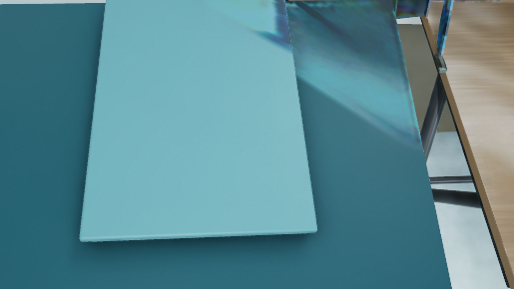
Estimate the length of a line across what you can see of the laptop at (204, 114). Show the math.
Actual size ≈ 23.9 cm
Endpoints: (92, 118), (301, 112)
Size in the image = √((301 - 92)² + (118 - 112)²) = 209 px
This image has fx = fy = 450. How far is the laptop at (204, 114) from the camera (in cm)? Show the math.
Distance from the camera = focal length · actual size / size in the image = 450 · 23.9 / 209 = 51.5 cm
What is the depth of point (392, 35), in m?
0.612
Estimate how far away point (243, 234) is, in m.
0.452
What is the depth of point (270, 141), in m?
0.500
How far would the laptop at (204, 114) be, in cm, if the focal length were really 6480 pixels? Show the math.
Distance from the camera = focal length · actual size / size in the image = 6480 · 23.9 / 209 = 741.0 cm
